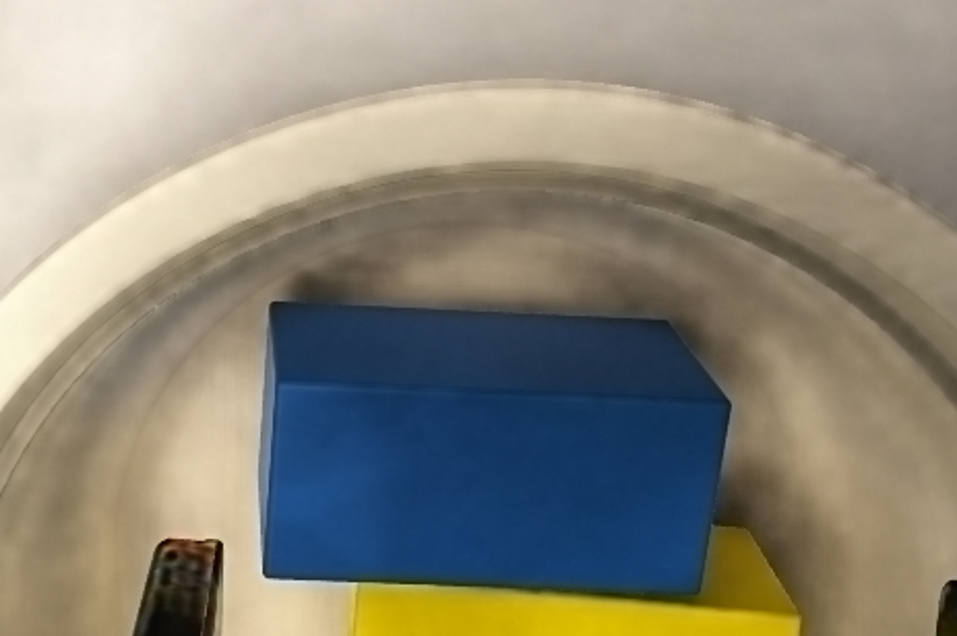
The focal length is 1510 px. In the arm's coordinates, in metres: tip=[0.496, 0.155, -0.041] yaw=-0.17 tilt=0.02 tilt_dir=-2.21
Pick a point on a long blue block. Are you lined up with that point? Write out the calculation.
Long blue block: pixel (377, 492)
Where the gripper would land: (521, 510)
Offset right in the image ≈ -0.019 m
Offset up in the image ≈ 0.002 m
Image right, in the arm's axes = (cos(yaw), sin(yaw)) = (cos(-0.17), sin(-0.17)) = (0.986, -0.169)
Image up, in the arm's axes = (-sin(yaw), cos(yaw)) = (0.169, 0.986)
Move = offset right * image right + offset up * image up = -0.019 * (0.986, -0.169) + 0.002 * (0.169, 0.986) = (-0.018, 0.005) m
Goal = tip + move = (0.496, 0.155) + (-0.018, 0.005) = (0.478, 0.160) m
Length of the move = sqrt((-0.018)^2 + 0.005^2) = 0.019 m
Lined up (within 0.02 m)? 0.019 < 0.02, so yes
